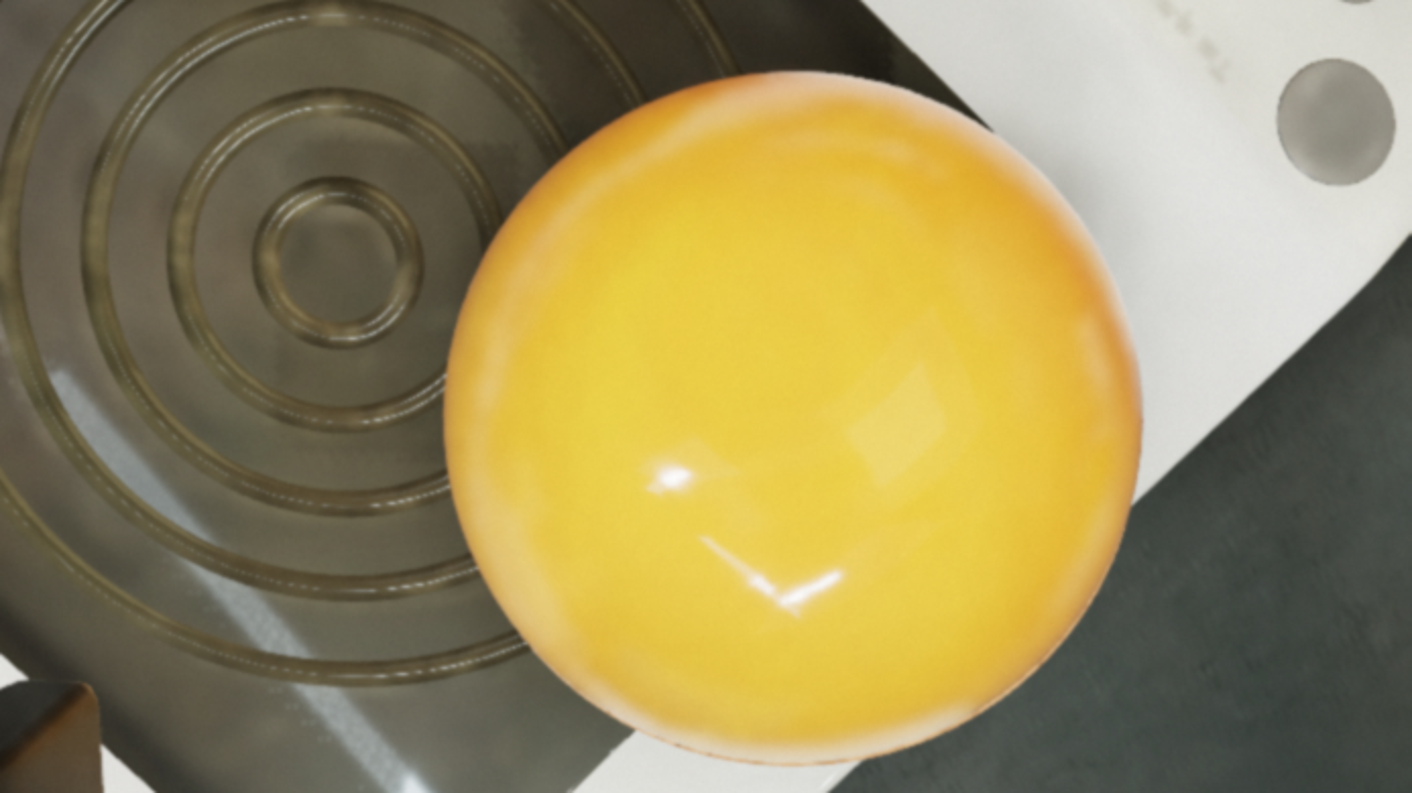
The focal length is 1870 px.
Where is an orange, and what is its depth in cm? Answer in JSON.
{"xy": [849, 328], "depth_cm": 14.1}
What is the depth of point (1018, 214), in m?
0.15
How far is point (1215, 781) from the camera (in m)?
0.23
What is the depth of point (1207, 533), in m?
0.23
